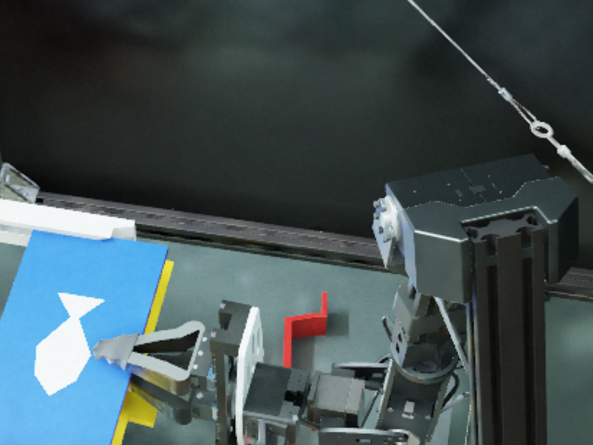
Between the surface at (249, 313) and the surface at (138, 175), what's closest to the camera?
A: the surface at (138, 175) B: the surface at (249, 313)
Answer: B
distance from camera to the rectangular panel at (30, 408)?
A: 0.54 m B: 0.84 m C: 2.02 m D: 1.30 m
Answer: D
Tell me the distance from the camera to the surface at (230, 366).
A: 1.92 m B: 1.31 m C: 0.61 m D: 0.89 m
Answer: B
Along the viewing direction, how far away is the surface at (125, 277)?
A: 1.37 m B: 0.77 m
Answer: A
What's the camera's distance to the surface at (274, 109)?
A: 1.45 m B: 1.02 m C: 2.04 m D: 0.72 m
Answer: A
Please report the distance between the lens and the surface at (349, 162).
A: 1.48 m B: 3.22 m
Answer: A
